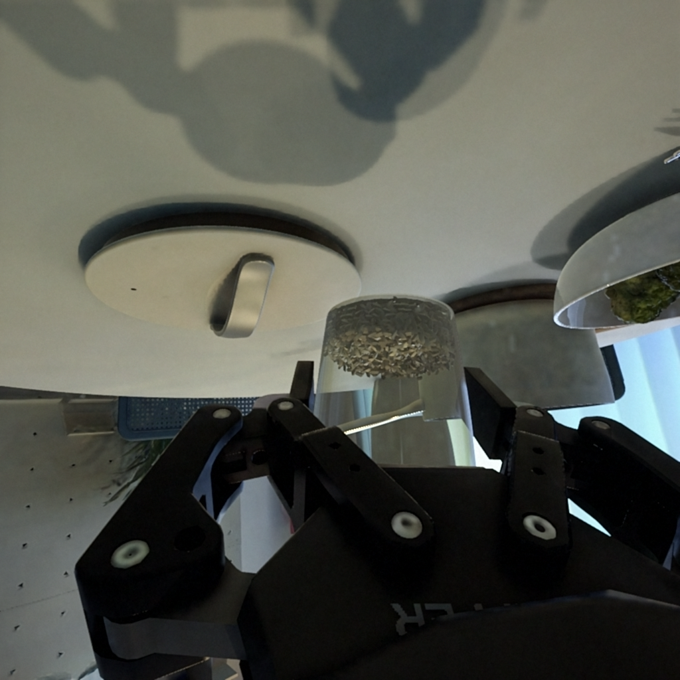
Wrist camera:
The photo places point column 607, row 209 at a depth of 25.4 cm.
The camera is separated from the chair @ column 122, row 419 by 111.9 cm.
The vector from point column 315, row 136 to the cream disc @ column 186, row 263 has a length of 11.8 cm.
